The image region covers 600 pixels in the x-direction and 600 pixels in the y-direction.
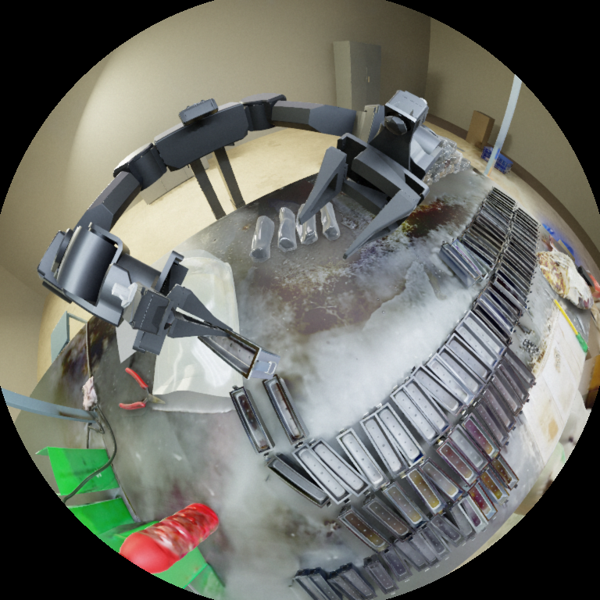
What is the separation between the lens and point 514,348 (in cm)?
33.8

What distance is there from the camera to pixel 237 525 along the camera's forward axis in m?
0.249

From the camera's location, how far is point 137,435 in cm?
34.6

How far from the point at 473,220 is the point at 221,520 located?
102.6 centimetres

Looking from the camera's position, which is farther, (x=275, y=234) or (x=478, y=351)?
(x=275, y=234)

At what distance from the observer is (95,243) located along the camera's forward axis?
0.124m

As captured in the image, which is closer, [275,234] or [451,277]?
[451,277]

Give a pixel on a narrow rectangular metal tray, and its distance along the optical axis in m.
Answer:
[389,459], 0.274 m

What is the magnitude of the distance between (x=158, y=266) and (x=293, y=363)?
1.714 ft

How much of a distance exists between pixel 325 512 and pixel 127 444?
49.5cm

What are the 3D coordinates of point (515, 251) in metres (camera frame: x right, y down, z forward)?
(0.674, -0.151, 0.419)

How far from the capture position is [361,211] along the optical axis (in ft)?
1.891

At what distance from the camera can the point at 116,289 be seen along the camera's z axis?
0.314ft

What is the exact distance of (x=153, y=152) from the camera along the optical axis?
0.387m

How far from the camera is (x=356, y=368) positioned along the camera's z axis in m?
0.387

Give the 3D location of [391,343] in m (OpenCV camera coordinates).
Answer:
(0.183, 0.087, 0.400)

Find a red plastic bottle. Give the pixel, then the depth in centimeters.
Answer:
(200,515), 22.7 centimeters

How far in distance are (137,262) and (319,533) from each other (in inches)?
20.80

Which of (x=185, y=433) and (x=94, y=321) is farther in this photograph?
(x=94, y=321)
